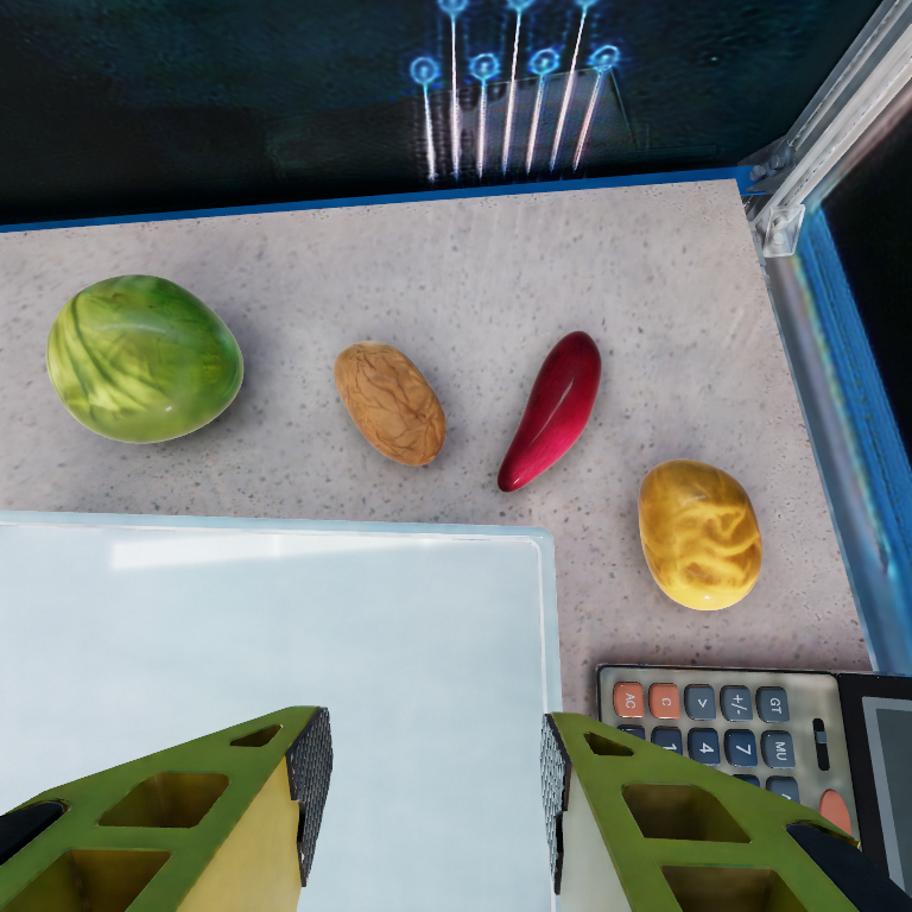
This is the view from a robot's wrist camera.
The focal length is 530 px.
depth from camera for the dark red vegetable
Measure in cm.
About 31.8cm.
How far should the end effector advance along its axis to be level with the brown potato? Measure in cm.
23.1cm more.
Could you estimate how far the green cabbage seen at (160,363) is from the fingertips of the gripper? Measure in cm.
27.0cm from the fingertips.
So if I just push forward from here, do I pass within 2cm of the brown potato?
No.
